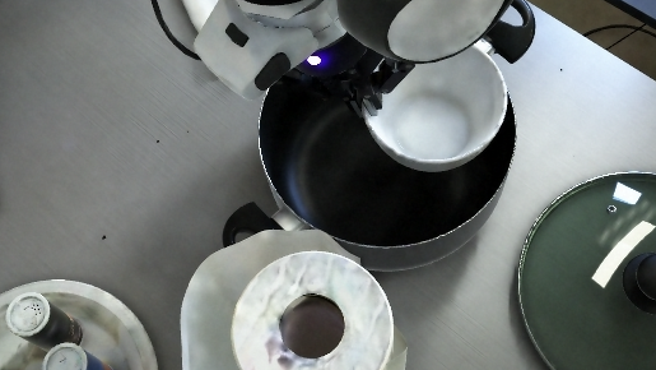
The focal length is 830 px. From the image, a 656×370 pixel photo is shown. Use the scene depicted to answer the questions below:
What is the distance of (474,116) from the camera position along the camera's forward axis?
80.1 centimetres

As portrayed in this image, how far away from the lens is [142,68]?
95.2cm

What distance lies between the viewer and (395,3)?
43.5cm

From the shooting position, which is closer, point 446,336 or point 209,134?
point 446,336

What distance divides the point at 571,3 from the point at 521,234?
4.385 feet

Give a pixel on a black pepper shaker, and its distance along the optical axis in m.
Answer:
[46,320], 0.745 m

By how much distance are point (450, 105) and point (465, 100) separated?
0.018 meters

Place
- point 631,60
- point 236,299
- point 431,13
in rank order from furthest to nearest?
point 631,60, point 236,299, point 431,13

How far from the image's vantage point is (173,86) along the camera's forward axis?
0.940 metres

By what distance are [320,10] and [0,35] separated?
22.66 inches

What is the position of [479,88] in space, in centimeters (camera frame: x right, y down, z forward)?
(14.3, -9.1, 78.6)

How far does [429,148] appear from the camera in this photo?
804mm

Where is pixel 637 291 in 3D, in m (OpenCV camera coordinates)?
(0.287, 0.099, 0.774)

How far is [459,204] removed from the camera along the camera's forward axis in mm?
855

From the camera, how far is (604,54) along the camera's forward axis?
91.6 cm

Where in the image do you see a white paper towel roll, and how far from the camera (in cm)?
(320, 329), 63.1 cm

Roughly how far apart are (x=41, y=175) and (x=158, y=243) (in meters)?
0.159

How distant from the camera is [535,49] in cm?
92.5

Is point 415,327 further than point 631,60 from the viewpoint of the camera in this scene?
No
